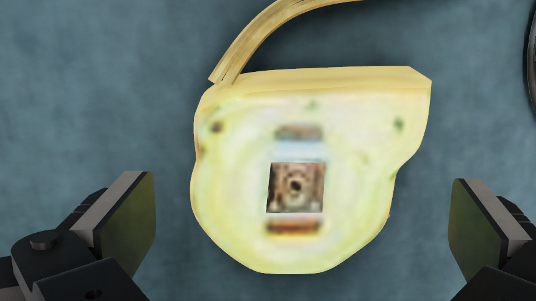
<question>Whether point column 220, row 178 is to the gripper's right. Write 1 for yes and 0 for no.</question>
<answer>0</answer>
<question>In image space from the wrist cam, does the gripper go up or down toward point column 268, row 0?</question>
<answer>It has to go up to point at point column 268, row 0.</answer>
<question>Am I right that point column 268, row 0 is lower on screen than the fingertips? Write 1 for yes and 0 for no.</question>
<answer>0.</answer>
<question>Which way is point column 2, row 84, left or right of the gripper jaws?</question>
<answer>It's left for point column 2, row 84.</answer>
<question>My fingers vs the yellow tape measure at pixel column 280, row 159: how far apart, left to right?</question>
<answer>Something like 0.007m to the left.</answer>
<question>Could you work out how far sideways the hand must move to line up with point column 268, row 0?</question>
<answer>0.013m to the left.</answer>
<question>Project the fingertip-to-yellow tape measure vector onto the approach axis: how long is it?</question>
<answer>I'd say 0.010m.</answer>
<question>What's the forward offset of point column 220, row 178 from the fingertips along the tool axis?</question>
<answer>Roughly 0.007m ahead of the tips.</answer>
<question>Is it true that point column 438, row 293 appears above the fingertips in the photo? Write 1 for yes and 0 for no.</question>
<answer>0.</answer>
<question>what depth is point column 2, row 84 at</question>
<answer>It's 0.177m away.</answer>
